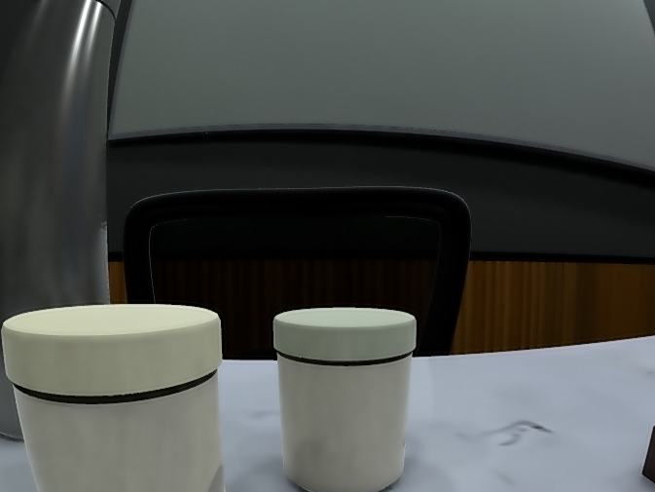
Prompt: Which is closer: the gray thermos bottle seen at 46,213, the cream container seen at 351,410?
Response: The cream container is in front.

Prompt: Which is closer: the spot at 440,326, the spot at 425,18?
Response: The spot at 440,326 is in front.

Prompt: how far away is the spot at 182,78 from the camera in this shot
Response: It's roughly 1177 millimeters from the lens.

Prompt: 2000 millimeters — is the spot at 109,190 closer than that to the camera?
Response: yes

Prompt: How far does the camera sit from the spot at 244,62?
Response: It's 1193 millimeters away.

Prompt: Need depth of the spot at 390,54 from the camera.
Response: Maybe 1226 millimeters.

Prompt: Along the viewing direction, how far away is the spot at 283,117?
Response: It's 1191 millimeters away.

